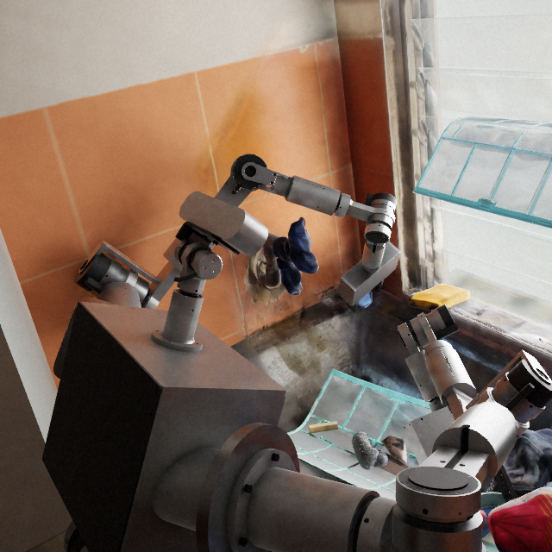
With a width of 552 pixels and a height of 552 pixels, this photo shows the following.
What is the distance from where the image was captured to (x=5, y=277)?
133.2 centimetres

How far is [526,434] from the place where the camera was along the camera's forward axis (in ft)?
3.85

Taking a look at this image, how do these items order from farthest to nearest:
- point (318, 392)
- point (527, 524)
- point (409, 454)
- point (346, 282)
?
point (318, 392), point (346, 282), point (409, 454), point (527, 524)

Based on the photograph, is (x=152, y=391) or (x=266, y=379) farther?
(x=266, y=379)

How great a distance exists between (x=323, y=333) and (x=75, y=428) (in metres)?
0.77

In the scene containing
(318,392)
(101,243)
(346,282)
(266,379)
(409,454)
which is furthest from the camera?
(318,392)

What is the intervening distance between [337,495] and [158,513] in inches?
8.72

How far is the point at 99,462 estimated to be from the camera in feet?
2.57

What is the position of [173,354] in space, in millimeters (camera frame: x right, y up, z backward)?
(-125, -96, -800)

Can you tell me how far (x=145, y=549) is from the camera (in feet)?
2.41

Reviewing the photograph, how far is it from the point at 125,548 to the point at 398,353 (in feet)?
2.92

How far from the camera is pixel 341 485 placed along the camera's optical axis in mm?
643

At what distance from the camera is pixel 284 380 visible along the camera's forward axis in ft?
4.80

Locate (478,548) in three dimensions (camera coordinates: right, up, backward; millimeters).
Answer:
(174, -235, -561)

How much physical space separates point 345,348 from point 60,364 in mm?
714

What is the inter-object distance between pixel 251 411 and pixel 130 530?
7.24 inches

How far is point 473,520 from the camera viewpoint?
57.1 centimetres

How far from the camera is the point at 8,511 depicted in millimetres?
2126

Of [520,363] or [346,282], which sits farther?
[346,282]

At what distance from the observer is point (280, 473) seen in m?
0.68

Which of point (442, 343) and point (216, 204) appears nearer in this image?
point (216, 204)

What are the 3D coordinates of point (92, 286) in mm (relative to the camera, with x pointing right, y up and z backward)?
(-322, -19, -1149)

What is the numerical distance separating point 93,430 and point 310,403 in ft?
2.41
